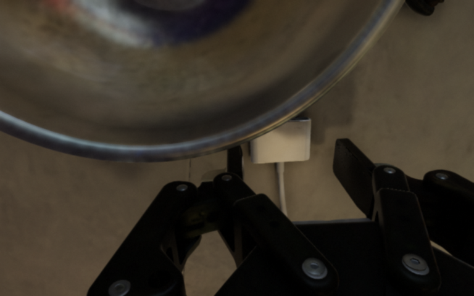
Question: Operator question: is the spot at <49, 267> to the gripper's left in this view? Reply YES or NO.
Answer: YES

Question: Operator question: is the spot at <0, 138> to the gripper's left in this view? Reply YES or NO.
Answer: YES

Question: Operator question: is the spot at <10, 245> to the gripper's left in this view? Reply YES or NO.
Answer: YES

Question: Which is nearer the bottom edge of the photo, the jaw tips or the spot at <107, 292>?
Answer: the spot at <107, 292>

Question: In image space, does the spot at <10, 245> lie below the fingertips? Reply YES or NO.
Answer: YES

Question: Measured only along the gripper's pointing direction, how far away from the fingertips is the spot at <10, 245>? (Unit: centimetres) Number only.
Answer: 0.8

